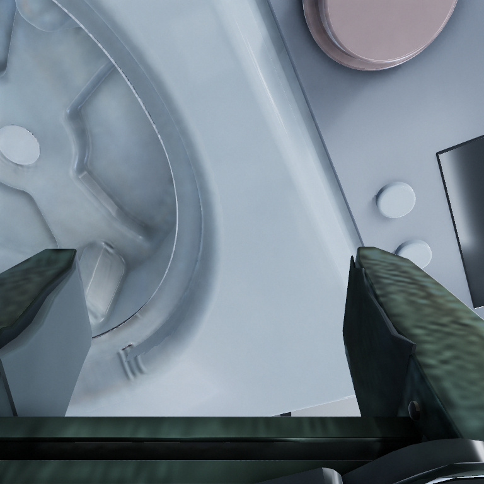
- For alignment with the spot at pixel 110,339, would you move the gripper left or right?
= left
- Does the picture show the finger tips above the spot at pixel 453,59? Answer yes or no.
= no
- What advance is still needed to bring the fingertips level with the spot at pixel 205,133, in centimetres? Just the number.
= 7.6
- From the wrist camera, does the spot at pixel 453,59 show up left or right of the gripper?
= right
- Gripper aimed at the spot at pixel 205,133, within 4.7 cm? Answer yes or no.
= yes
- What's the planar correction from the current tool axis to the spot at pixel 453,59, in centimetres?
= right by 8.0, then up by 4.4
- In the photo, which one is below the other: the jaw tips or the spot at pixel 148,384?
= the spot at pixel 148,384
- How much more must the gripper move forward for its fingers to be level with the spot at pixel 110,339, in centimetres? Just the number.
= 13.1
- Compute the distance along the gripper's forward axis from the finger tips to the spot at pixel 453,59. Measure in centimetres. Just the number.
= 8.3
